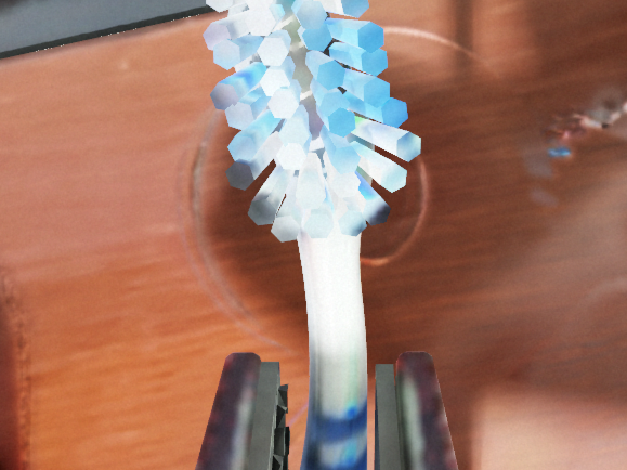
Could you estimate how far point (420, 39) is from the camera?
22.7 cm
distance camera point (235, 413)
10.4 cm
Tell me: point (396, 122) or point (135, 102), which is nearer the camera?
point (396, 122)
Measure point (82, 290) to point (255, 238), straight line.
4.4 cm
